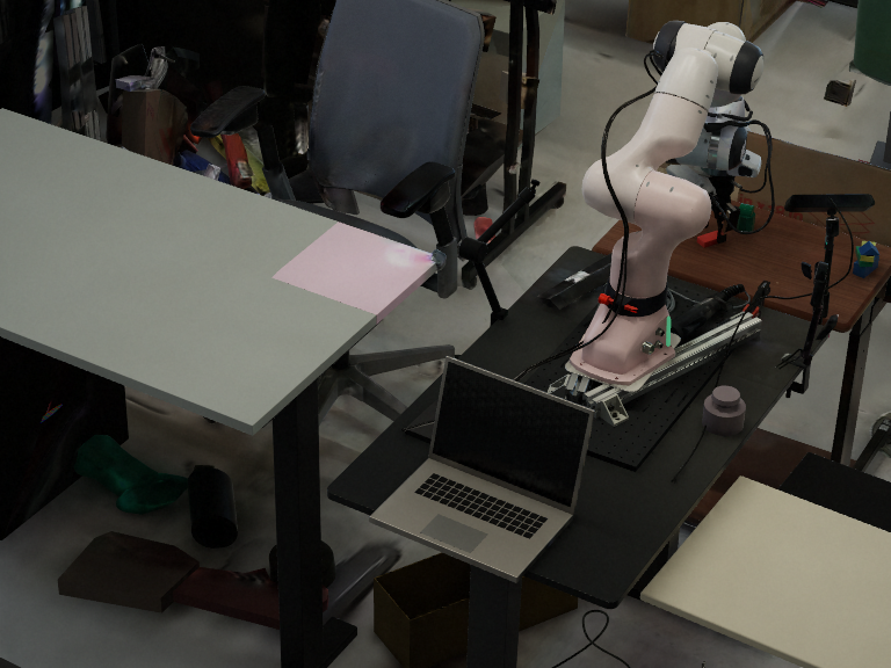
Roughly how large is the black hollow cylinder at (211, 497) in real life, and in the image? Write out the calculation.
Real size ≈ 20.2 cm
Opposite edges: (209, 467), (215, 548)
Size in the image = √((215 − 209)² + (548 − 467)²) = 81 px
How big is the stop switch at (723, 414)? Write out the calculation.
Real size ≈ 9.6 cm
Opposite edges: (721, 435), (727, 386)
Size in the image = √((727 − 721)² + (435 − 386)²) = 49 px
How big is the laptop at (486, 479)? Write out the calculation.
Real size ≈ 34.0 cm
Opposite edges: (454, 557), (526, 385)
Size in the image = √((526 − 454)² + (557 − 385)²) = 186 px
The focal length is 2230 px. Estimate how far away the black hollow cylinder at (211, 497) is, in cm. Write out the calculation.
Distance from the camera = focal length × real size ÷ size in the image = 2230 × 20.2 ÷ 81 = 556.1 cm
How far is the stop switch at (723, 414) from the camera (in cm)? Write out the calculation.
Distance from the camera = focal length × real size ÷ size in the image = 2230 × 9.6 ÷ 49 = 436.9 cm
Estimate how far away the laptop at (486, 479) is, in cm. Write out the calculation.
Distance from the camera = focal length × real size ÷ size in the image = 2230 × 34.0 ÷ 186 = 407.6 cm
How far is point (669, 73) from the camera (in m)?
4.23
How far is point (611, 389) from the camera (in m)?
4.33
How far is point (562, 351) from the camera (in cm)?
436.2
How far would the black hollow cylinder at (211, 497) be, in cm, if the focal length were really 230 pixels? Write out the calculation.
Distance from the camera = focal length × real size ÷ size in the image = 230 × 20.2 ÷ 81 = 57.4 cm
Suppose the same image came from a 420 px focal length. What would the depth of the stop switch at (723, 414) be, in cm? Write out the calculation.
Distance from the camera = focal length × real size ÷ size in the image = 420 × 9.6 ÷ 49 = 82.3 cm
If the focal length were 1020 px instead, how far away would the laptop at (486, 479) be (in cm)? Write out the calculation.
Distance from the camera = focal length × real size ÷ size in the image = 1020 × 34.0 ÷ 186 = 186.5 cm
